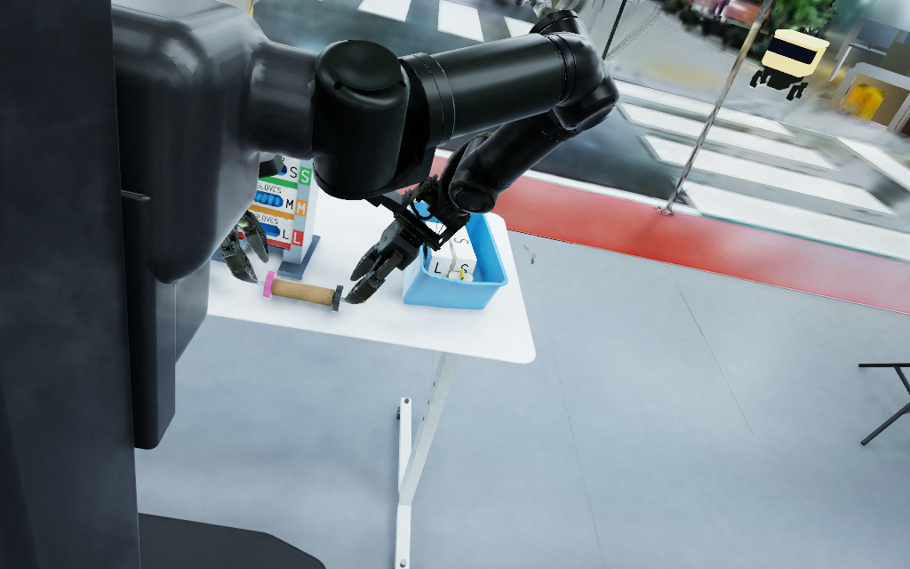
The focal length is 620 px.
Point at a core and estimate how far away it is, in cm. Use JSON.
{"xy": [296, 292], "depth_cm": 112.4}
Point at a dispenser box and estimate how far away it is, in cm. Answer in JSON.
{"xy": [300, 255], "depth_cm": 121.4}
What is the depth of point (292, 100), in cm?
54.1
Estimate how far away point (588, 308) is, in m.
2.897
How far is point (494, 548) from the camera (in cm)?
172.6
